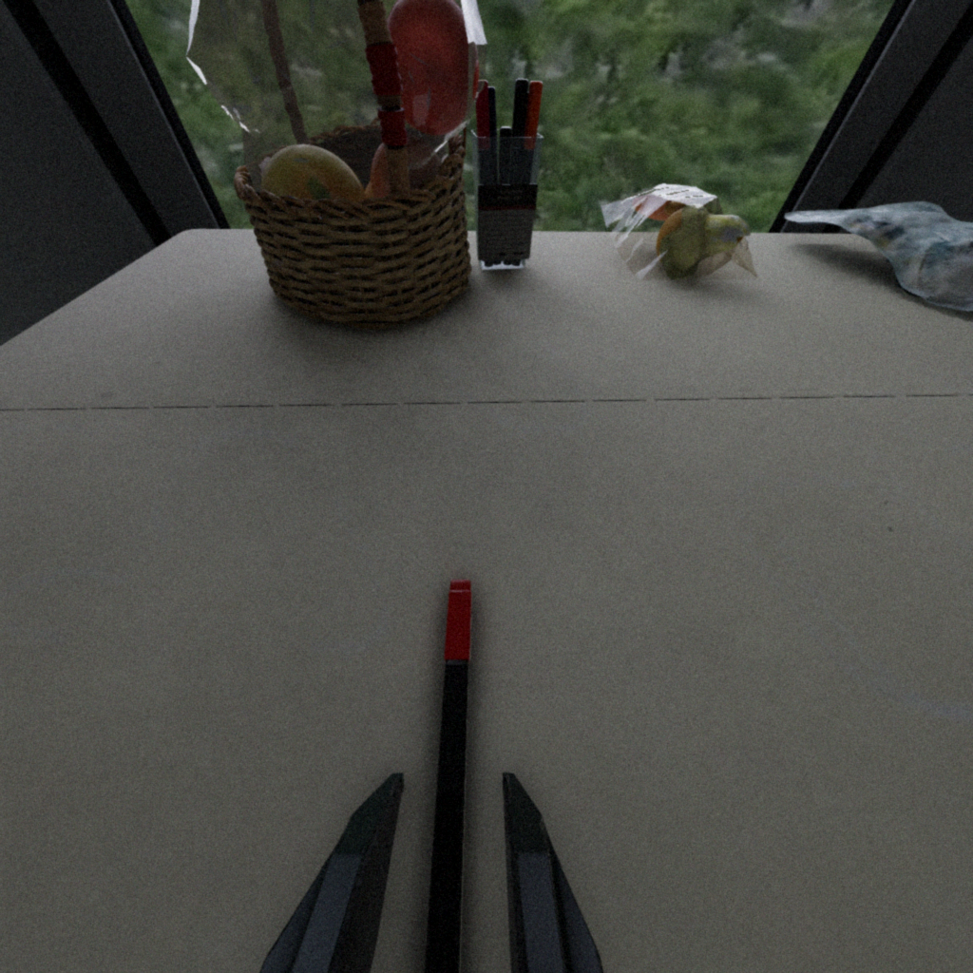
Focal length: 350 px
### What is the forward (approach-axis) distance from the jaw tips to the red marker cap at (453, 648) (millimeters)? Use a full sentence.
The gripper's remaining advance to be level with the red marker cap at (453, 648) is 40 millimeters.

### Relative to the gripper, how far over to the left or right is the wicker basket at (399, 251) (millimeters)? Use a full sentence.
The side offset from the fingertips to the wicker basket at (399, 251) works out to 62 millimeters left.

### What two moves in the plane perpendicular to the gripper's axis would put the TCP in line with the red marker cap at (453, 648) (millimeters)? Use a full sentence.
In the end effector's frame, pointing the fingers straight at the red marker cap at (453, 648) calls for a shift of 3 millimeters left and 16 millimeters up.

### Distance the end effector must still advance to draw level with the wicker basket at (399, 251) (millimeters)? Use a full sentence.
The approach depth from the fingertips to the wicker basket at (399, 251) is about 231 millimeters.

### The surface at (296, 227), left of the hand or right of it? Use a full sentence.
In this image, the surface at (296, 227) sits on the gripper's left.

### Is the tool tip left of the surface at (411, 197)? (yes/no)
no

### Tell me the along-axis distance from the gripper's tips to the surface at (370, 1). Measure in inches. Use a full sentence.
Only counting the approach direction, the surface at (370, 1) is forward of the fingertip plane by 6.2 inches.

